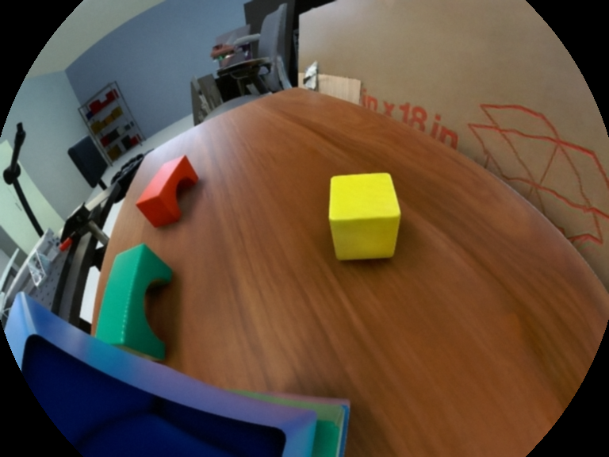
At what distance from the camera does the yellow cube at pixel <359, 227> appear, in centimetres?
Answer: 8.5
What distance separates the red arch block at pixel <162, 186> from the camera, in centimetres?
Answer: 14.2
please estimate depth for the surface at <453, 237>
Answer in centimetres.
Answer: 9.8
Tell me if the green arch block at pixel <125, 326> is farther away than the surface at <438, 61>. Write 1 for yes and 0 for no.
Answer: 0
Now find how far the red arch block at pixel <162, 186> is from the yellow cube at pixel <359, 227>. Answer in centimetres.
Answer: 14.6
